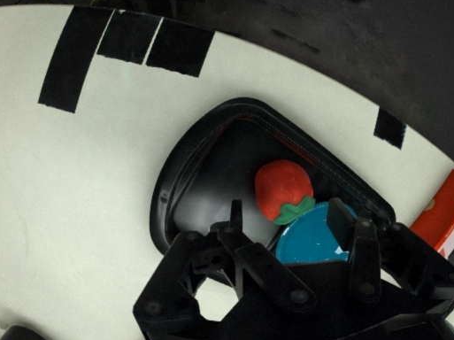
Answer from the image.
the stuffed strawberry located at [278, 200] how wide
A. 4.8 cm B. 9.3 cm C. 2.4 cm D. 1.2 cm
Answer: A
What's the distance from my viewpoint to the stuffed strawberry located at [278, 200]?
A. 18.6 cm B. 10.6 cm
Answer: A
